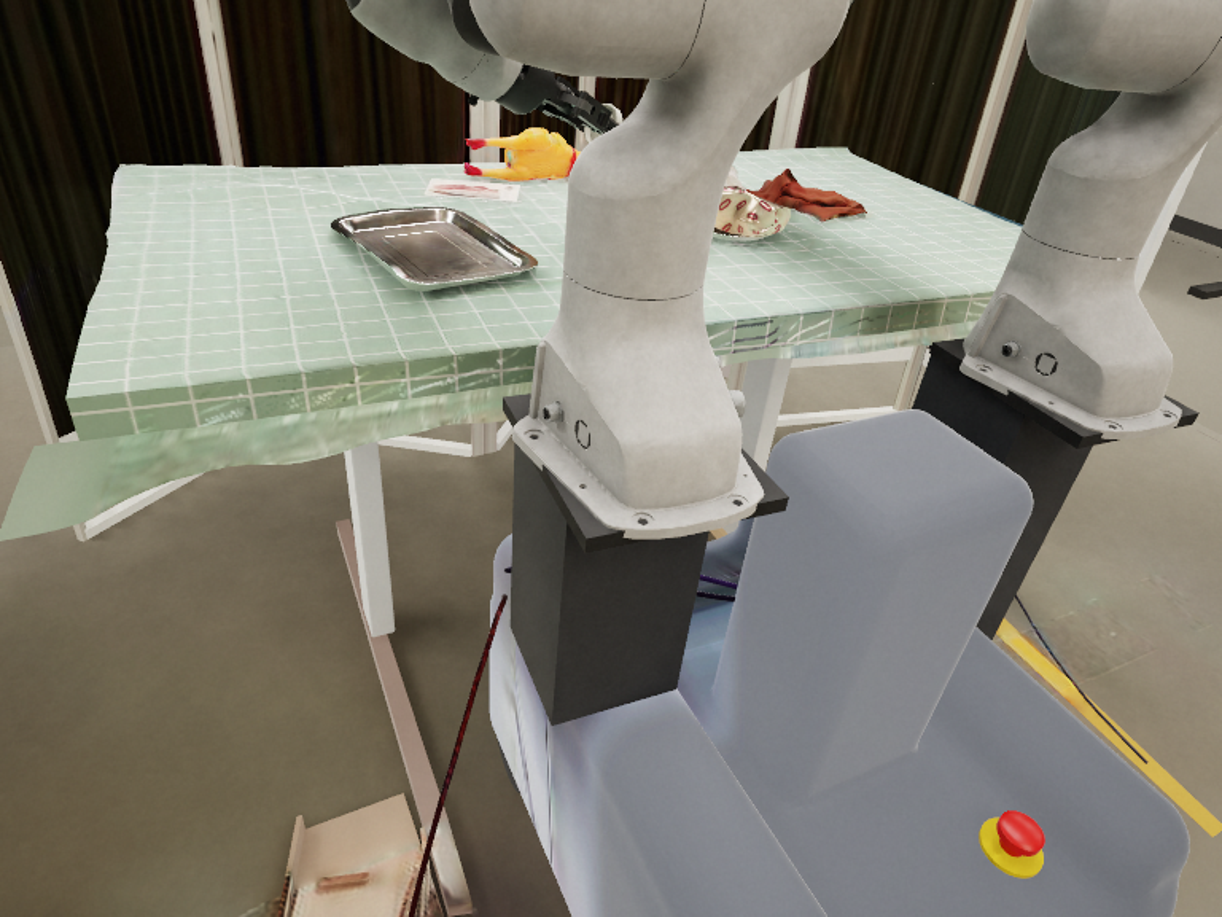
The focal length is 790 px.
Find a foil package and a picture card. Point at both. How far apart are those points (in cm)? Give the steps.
Foil package: at (734, 201), depth ≈ 114.1 cm
Picture card: at (494, 191), depth ≈ 124.0 cm
Difference in the image plane ≈ 36.6 cm
Depth difference = 124.0 − 114.1 = 9.9 cm
Distance = √(difference in the image plane² + depth difference²) = √(36.6² + 9.9²) = 37.9 cm
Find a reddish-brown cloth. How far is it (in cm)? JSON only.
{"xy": [809, 199], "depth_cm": 129.9}
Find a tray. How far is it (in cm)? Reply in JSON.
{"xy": [439, 258], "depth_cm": 98.7}
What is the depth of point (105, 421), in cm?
67.8
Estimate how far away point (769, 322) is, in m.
0.935
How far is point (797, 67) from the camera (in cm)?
52.6
